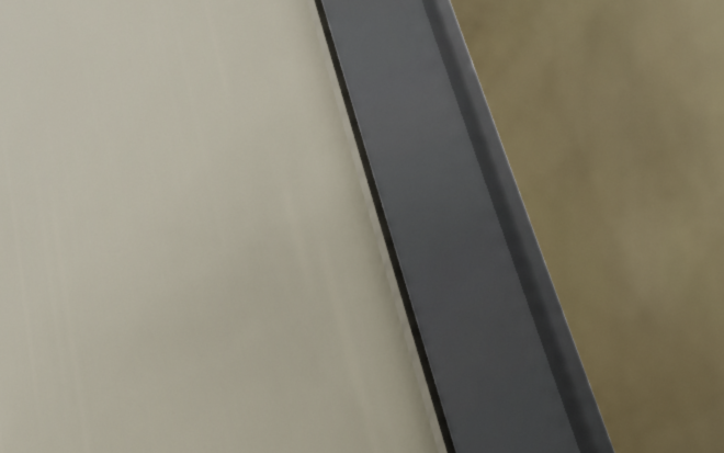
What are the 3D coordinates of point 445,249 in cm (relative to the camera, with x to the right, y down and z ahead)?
(1.0, 0.3, 11.6)

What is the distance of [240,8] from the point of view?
0.156 m

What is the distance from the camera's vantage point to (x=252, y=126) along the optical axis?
5.91 inches

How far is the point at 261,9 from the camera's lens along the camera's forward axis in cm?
15.3

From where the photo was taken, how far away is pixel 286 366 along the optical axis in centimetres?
13.7

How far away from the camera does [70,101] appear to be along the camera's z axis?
190 mm

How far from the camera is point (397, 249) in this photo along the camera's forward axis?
0.395ft

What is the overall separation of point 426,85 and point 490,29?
0.308 metres

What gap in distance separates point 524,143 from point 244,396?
0.275 metres

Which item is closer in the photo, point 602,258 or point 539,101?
point 602,258

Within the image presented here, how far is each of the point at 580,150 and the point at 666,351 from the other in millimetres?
85

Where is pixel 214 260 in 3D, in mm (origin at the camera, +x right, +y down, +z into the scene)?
(-23, 5, 152)

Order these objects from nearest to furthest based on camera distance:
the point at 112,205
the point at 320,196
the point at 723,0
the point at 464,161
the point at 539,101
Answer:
1. the point at 464,161
2. the point at 320,196
3. the point at 112,205
4. the point at 723,0
5. the point at 539,101

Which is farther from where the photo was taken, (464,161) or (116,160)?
(116,160)

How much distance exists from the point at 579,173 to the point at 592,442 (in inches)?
11.33

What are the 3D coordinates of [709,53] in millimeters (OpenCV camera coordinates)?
(127, -63, 358)

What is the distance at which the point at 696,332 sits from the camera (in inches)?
13.40

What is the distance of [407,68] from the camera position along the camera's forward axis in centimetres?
12.5

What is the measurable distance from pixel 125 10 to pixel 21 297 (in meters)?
0.060

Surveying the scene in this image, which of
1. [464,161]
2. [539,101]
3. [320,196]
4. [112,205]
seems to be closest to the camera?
[464,161]

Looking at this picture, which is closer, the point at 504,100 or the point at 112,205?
the point at 112,205

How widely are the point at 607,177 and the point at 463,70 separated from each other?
26.3 cm

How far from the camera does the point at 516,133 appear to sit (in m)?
0.401
